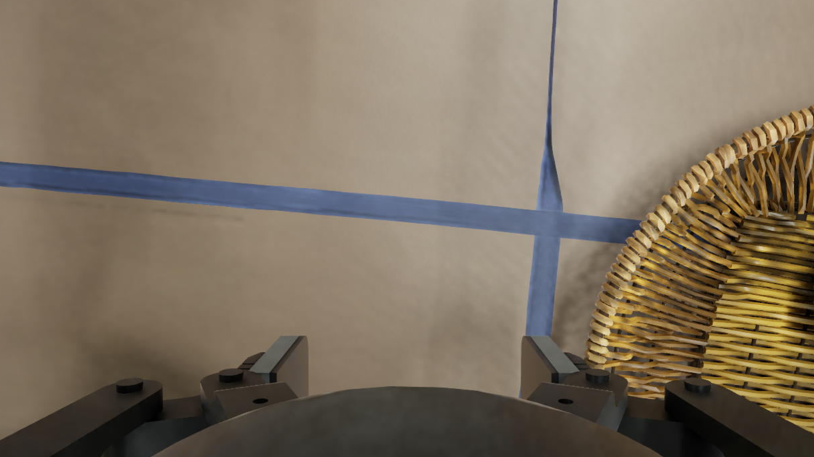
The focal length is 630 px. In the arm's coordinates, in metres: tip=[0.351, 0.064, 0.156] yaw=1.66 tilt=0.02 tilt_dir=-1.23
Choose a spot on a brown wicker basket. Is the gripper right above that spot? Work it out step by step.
Brown wicker basket: at (750, 233)
Spot straight below the gripper: (420, 309)
Offset right in the image ≈ 0.126 m
Offset up in the image ≈ 0.033 m
Image right, in the arm's axes = (cos(yaw), sin(yaw)) = (cos(1.66), sin(1.66)) = (-0.089, 0.996)
Image up, in the arm's axes = (-sin(yaw), cos(yaw)) = (-0.996, -0.089)
Move = offset right * image right + offset up * image up = 0.126 * (-0.089, 0.996) + 0.033 * (-0.996, -0.089) = (-0.044, 0.123) m
Goal = tip + move = (0.351, 0.064) + (-0.044, 0.123) = (0.307, 0.187) m
Length of the move = sqrt((-0.044)^2 + 0.123^2) = 0.131 m
Lined up (within 0.02 m)? 0.131 >= 0.02, so no
